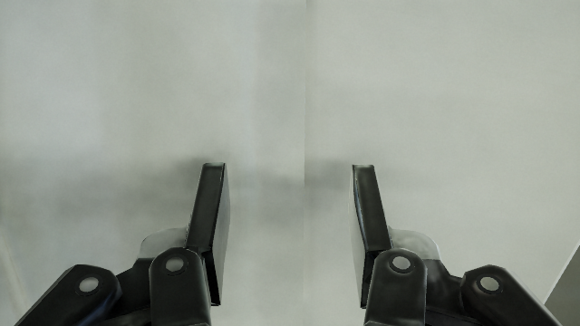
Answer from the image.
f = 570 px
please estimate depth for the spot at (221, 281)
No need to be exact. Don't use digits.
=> Sixteen centimetres
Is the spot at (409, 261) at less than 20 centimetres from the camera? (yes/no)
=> Yes
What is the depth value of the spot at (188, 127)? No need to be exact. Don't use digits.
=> Seventeen centimetres
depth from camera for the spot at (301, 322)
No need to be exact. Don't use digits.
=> Twenty-three centimetres
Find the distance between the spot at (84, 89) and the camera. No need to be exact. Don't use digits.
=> Seventeen centimetres
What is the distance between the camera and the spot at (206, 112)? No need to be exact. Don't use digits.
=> Seventeen centimetres
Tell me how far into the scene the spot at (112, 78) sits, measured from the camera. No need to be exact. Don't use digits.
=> Sixteen centimetres
